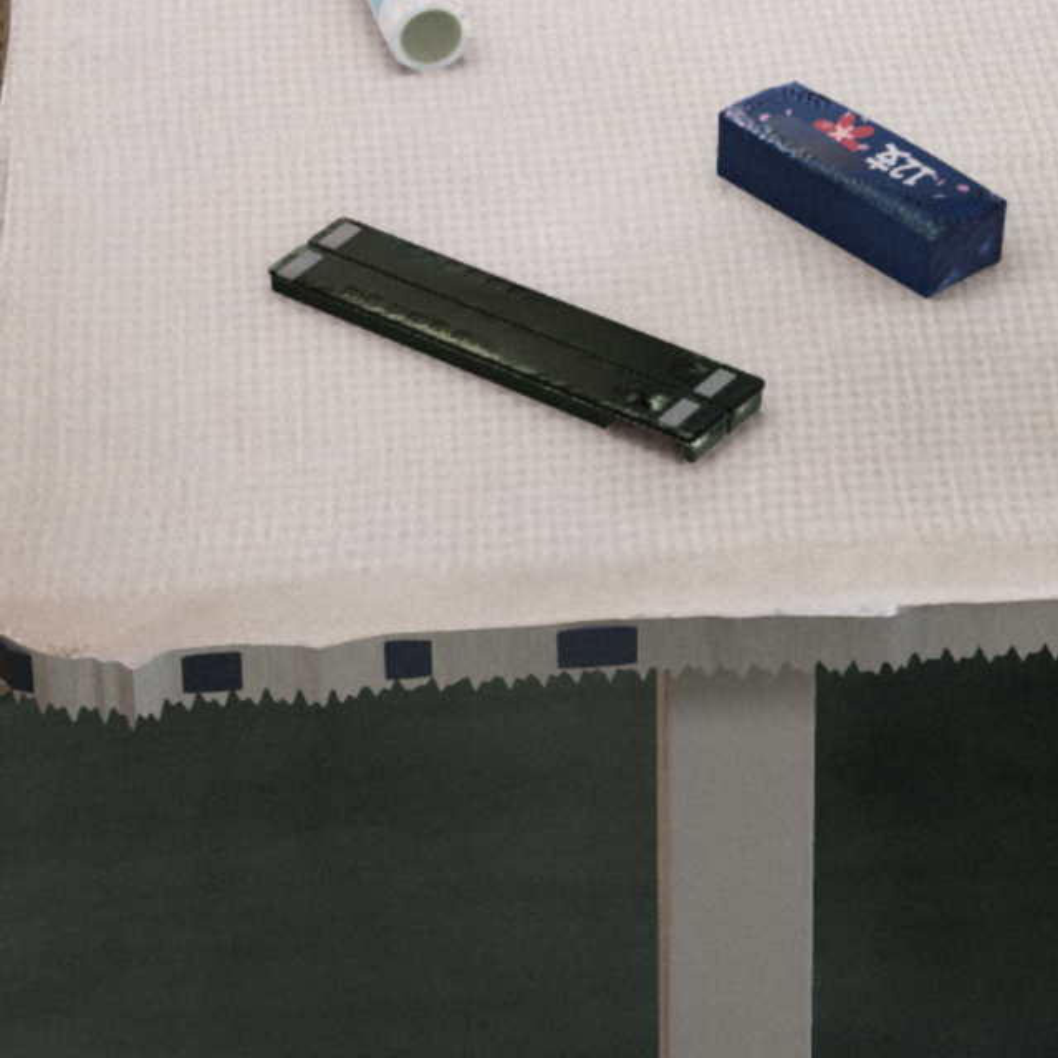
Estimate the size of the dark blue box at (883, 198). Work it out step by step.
Physical size ≈ 17.2 cm
Edges: (727, 106), (993, 264)
Apparent size = √((993 - 727)² + (264 - 106)²) = 309 px
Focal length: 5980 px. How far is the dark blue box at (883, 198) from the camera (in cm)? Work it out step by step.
Depth = focal length · physical size / apparent size = 5980 · 17.2 / 309 = 332.9 cm
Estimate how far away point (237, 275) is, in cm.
310.0
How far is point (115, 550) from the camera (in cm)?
289.6
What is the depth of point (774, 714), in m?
3.17
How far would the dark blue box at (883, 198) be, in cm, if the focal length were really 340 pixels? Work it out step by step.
Depth = focal length · physical size / apparent size = 340 · 17.2 / 309 = 18.9 cm
